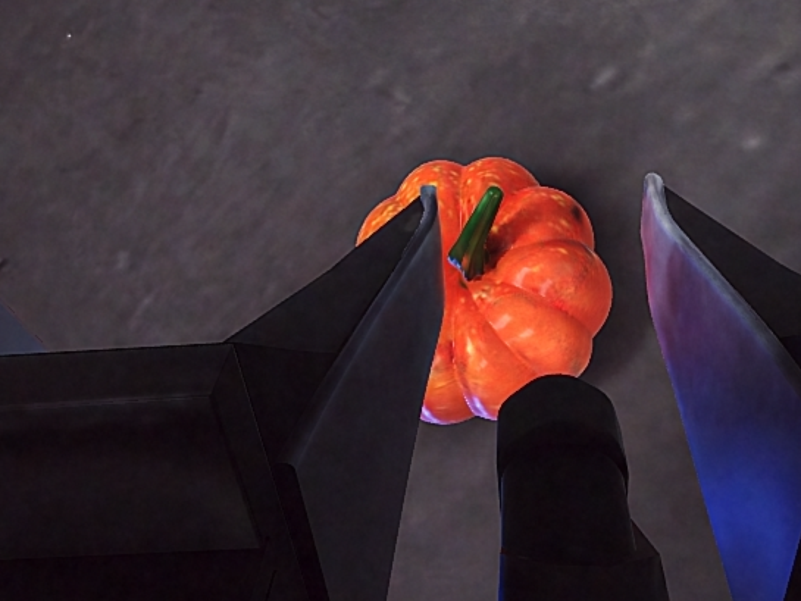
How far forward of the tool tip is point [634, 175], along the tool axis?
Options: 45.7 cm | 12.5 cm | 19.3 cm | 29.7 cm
12.5 cm
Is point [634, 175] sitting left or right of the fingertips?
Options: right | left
right
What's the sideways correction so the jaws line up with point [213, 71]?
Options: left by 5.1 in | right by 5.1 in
left by 5.1 in
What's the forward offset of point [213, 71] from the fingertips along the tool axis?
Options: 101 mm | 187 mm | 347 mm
187 mm
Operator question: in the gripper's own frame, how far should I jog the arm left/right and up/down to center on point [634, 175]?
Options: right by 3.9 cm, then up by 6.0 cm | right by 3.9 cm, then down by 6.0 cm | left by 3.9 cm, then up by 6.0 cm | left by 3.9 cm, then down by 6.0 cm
right by 3.9 cm, then down by 6.0 cm
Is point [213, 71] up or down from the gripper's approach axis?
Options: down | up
down
